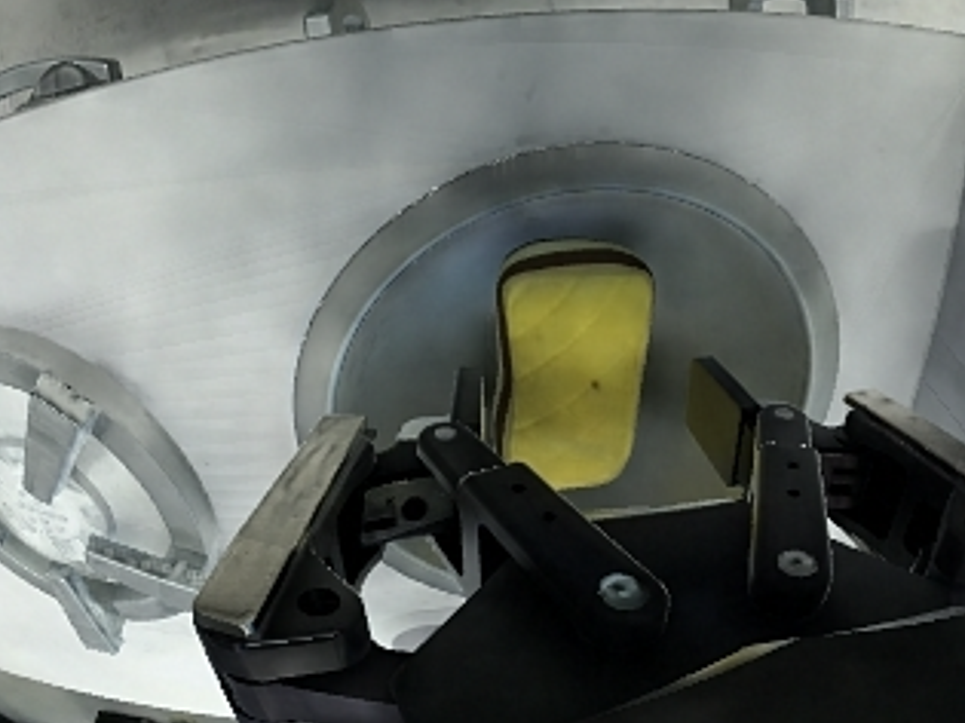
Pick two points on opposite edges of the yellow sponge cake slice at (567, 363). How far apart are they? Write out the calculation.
True size ~ 4.7 cm
Opposite edges: (496, 362), (642, 366)
Apparent size = sqrt((642 - 496)**2 + (366 - 362)**2) = 146 px
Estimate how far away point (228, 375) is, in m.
0.151
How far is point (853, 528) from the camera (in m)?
0.110
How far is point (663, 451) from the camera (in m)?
0.218
